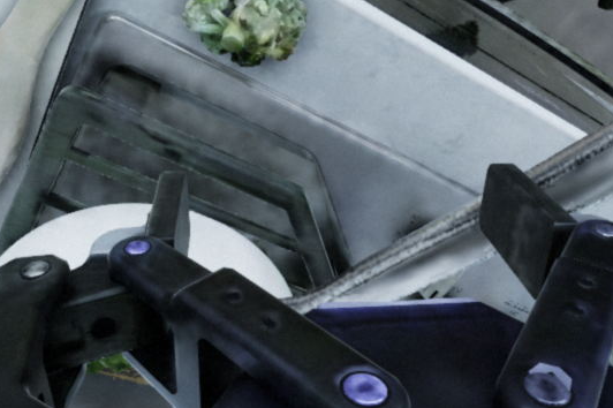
Q1. Along the gripper's pointing direction, how far is the fingertip plane from the hob grate @ x=111, y=104? Tell me briefly.
A1. Estimated 14.1 centimetres.

Q2. Vertical misalignment, gripper frame, to the green vegetable @ x=257, y=37: how much and which way? Tell me briefly.
A2. 1.2 centimetres up relative to the gripper axis.

Q3. So how far away from us is the green vegetable @ x=257, y=37 in this picture? Tell me briefly.
A3. Approximately 29.9 centimetres.

Q4. Compute the lateral displacement of the hob grate @ x=111, y=104 from the center of the fingertips. Answer in a sentence.
A4. That's 9.7 centimetres to the left.

Q5. Are the gripper and the surface at x=399, y=105 aligned to within 3.8 centimetres? Answer yes or no.
A5. no

